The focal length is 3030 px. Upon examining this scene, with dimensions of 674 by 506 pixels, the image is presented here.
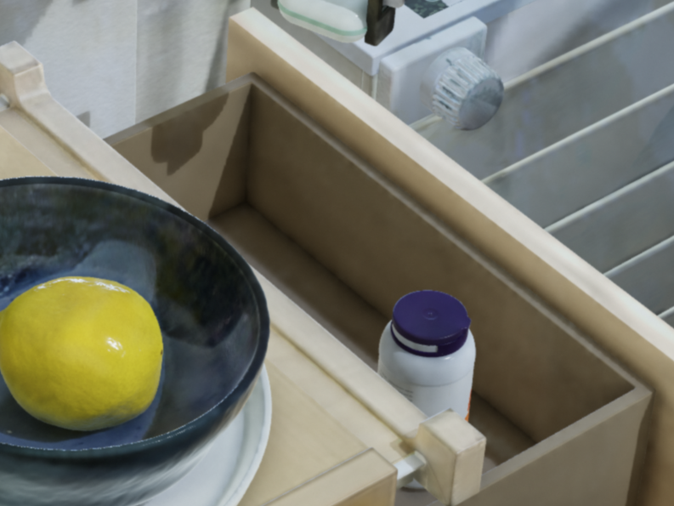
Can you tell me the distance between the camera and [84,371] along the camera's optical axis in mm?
1319

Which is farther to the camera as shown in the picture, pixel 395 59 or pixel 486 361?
pixel 395 59

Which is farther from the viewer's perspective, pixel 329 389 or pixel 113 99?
pixel 113 99

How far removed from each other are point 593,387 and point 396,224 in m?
0.159

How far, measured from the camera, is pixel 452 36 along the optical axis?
1.841m

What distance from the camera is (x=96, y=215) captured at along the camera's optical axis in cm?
140.1

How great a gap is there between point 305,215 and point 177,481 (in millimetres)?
437

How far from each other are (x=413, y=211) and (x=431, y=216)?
0.010 meters

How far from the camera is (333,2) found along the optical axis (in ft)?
5.221

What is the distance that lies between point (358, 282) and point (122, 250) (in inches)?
13.28

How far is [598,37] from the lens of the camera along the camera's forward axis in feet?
6.468

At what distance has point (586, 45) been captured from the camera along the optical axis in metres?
1.964

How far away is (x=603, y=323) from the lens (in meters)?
1.570

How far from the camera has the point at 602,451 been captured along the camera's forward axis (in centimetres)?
154.8

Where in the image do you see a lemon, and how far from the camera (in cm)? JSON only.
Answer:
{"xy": [86, 369], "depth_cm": 131.9}

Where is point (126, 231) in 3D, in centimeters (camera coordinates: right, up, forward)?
(-9.7, 1.0, 140.1)

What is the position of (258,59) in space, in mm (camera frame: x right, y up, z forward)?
(-45, 111, 1732)

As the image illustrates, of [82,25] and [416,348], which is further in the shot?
[82,25]
